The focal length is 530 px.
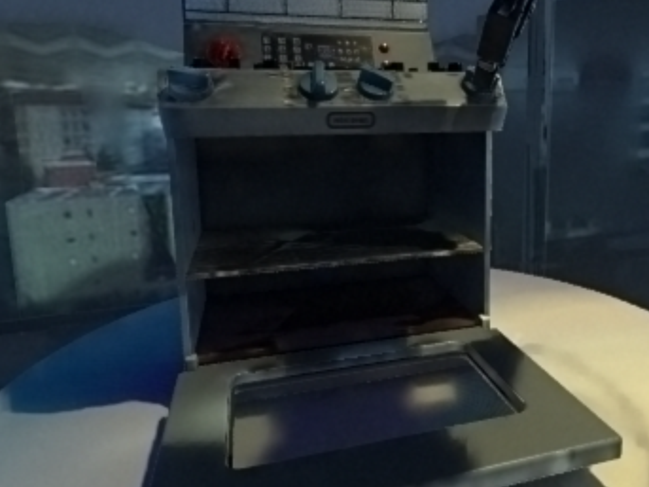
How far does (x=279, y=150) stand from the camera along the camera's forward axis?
79.8 cm

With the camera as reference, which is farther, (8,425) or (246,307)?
(246,307)

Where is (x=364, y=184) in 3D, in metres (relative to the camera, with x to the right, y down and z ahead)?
(0.071, -0.100, 0.827)

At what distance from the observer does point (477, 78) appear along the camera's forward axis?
508 millimetres

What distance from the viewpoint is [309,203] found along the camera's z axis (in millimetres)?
824

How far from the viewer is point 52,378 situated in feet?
2.435

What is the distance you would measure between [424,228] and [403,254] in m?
0.142

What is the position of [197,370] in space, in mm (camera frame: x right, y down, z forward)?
(-124, 127, 608)

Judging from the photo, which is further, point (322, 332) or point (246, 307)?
point (246, 307)

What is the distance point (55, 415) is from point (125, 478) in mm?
163

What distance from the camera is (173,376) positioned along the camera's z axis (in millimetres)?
718

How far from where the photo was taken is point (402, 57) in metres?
0.744

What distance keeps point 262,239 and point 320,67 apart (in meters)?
0.289

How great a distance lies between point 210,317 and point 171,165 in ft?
0.846

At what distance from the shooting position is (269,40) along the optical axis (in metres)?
0.725

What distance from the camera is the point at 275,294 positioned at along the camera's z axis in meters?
0.831
